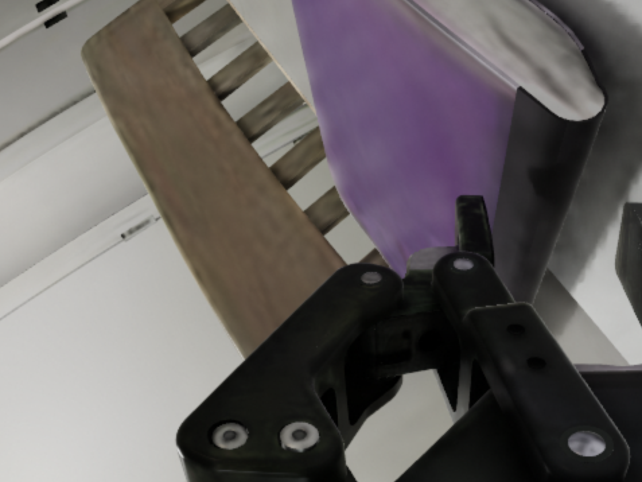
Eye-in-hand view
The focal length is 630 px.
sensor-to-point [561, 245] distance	21.3cm
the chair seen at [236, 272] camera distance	46.7cm
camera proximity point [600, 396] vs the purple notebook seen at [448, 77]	point [600, 396]
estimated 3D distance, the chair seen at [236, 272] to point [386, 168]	20.8cm
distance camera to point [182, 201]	51.7cm
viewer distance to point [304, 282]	43.9cm
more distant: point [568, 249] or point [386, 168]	point [386, 168]
